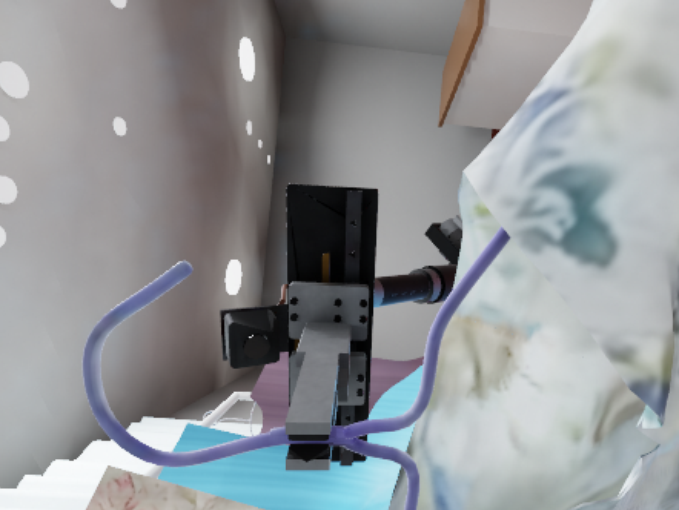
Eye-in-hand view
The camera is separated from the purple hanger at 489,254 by 107 millimetres.
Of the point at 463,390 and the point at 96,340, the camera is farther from the point at 463,390.
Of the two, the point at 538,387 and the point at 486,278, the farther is the point at 486,278.
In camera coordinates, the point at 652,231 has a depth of 84 millimetres.
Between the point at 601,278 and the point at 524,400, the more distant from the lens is the point at 524,400.
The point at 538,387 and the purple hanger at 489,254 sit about 70 millimetres from each other.
